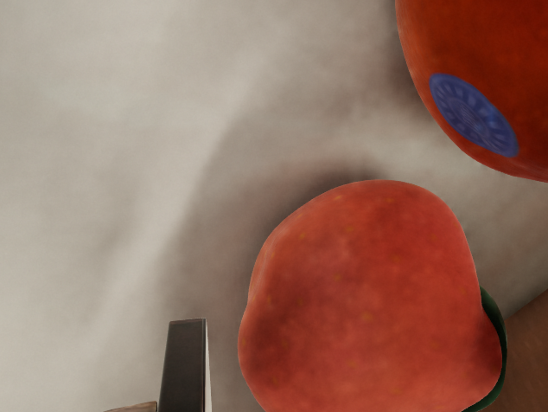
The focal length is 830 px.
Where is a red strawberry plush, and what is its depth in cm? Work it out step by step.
Location: (336, 283)
Edge pixels: (242, 375), (475, 269)
Size in pixels = sqrt((475 - 242)^2 + (375 - 269)^2) = 256 px
Actual size: about 5.0 cm
Depth = focal length * actual size / size in pixels = 830 * 5.0 / 256 = 16.2 cm
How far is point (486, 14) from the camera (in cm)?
12.5
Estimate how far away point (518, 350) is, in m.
0.209
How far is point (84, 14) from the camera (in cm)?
15.6
